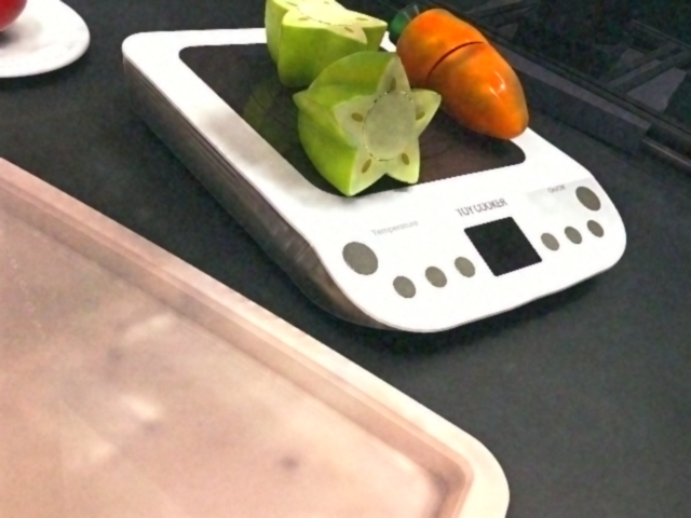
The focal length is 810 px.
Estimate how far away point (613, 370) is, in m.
0.296
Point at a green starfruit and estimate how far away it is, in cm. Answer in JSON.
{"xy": [341, 123], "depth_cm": 25.7}
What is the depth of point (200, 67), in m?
0.325
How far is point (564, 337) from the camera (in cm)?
30.5
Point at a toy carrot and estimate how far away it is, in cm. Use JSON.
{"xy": [410, 27], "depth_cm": 34.6}
